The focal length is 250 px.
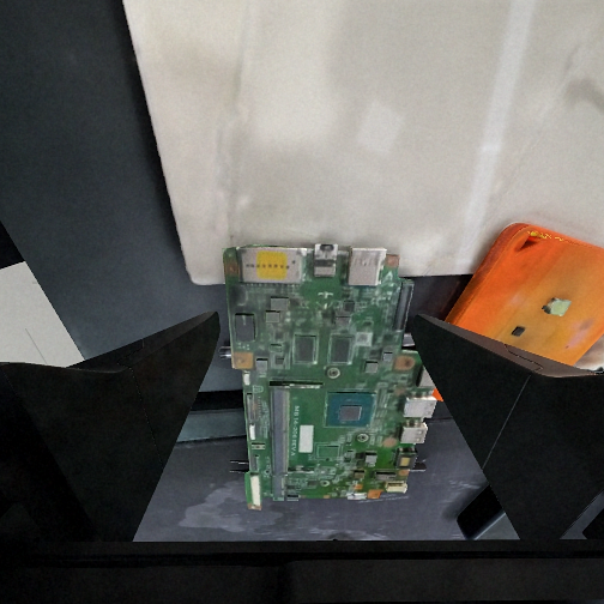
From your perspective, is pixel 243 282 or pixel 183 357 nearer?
pixel 183 357

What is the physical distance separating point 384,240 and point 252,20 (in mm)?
86

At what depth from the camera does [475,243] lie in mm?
115

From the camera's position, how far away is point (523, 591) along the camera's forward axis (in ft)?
0.081

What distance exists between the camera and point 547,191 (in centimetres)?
10.6

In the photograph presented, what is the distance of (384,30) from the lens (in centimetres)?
8.1

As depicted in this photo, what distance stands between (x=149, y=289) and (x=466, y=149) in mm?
154

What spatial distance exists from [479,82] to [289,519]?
0.999ft

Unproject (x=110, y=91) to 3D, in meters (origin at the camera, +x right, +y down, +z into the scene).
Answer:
(-0.070, -0.077, 0.092)

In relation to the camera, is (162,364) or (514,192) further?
(514,192)

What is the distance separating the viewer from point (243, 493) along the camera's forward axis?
19.3 cm

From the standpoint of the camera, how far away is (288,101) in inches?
3.45

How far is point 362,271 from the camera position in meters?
0.108

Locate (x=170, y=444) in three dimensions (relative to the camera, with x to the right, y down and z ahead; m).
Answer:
(-0.040, 0.043, 0.076)

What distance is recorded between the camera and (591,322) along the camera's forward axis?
0.129 m

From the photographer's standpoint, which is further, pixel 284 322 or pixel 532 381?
pixel 284 322

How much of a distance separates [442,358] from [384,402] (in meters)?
0.063
